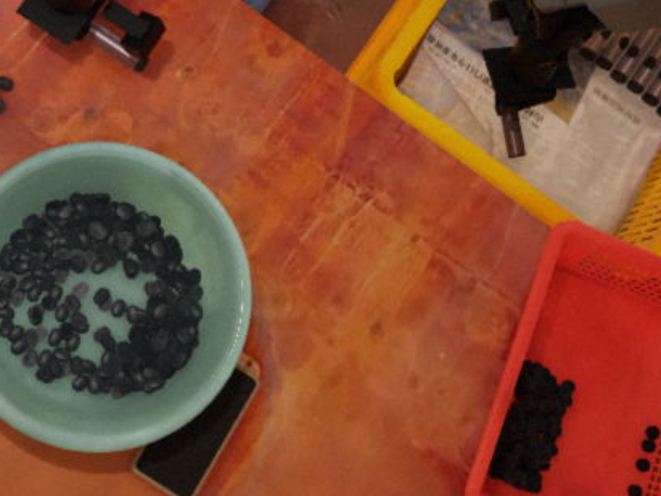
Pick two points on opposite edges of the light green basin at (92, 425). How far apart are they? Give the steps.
True size: about 30.8 cm
Opposite edges: (97, 141), (97, 452)
Size in pixels = 452 - 141 = 311 px
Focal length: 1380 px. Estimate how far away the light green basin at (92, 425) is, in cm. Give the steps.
Distance = focal length * true size / size in pixels = 1380 * 30.8 / 311 = 136.7 cm
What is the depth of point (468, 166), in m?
1.621
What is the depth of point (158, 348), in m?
1.441
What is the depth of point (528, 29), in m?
1.646
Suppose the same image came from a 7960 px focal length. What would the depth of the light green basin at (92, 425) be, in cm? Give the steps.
Distance = focal length * true size / size in pixels = 7960 * 30.8 / 311 = 788.3 cm
